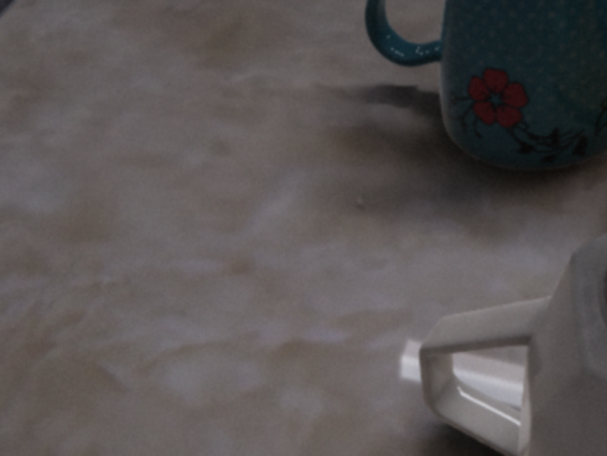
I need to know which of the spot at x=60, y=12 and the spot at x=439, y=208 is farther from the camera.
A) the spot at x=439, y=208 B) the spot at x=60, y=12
B) the spot at x=60, y=12
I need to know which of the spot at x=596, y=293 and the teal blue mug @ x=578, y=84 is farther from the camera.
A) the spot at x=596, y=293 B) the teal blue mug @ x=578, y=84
B) the teal blue mug @ x=578, y=84
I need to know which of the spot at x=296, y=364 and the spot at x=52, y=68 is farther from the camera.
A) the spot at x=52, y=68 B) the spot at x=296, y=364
A) the spot at x=52, y=68
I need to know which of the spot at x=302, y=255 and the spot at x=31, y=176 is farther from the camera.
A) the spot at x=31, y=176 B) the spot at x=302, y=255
A) the spot at x=31, y=176
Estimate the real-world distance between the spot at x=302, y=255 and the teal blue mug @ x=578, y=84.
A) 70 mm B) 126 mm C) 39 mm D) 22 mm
B) 126 mm
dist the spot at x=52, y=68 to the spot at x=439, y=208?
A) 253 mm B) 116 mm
A) 253 mm
